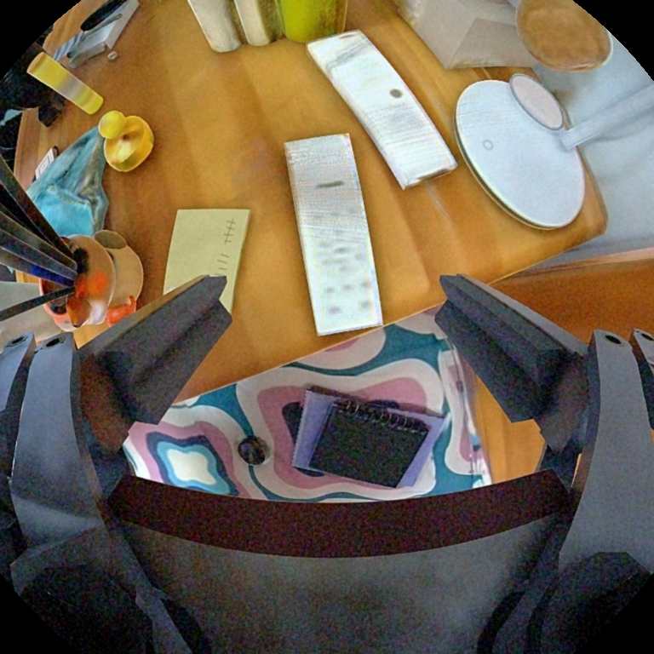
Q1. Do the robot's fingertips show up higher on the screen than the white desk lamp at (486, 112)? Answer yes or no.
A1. No.

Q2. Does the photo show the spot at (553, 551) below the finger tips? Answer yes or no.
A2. Yes.

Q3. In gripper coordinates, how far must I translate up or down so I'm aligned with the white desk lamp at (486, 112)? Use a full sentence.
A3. The TCP, moving up or down in the gripper's frame to center on the white desk lamp at (486, 112), needs to go 128 millimeters up.

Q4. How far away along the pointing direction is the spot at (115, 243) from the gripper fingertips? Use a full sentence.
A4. The gripper's remaining advance to be level with the spot at (115, 243) is 49 millimeters.

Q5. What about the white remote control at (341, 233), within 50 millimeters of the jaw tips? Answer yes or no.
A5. No.

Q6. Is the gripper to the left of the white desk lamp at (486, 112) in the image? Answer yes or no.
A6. Yes.

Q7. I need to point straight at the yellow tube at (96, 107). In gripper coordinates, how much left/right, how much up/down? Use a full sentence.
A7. The alignment correction needed for the yellow tube at (96, 107) in the end effector's frame is 245 millimeters left and 178 millimeters up.

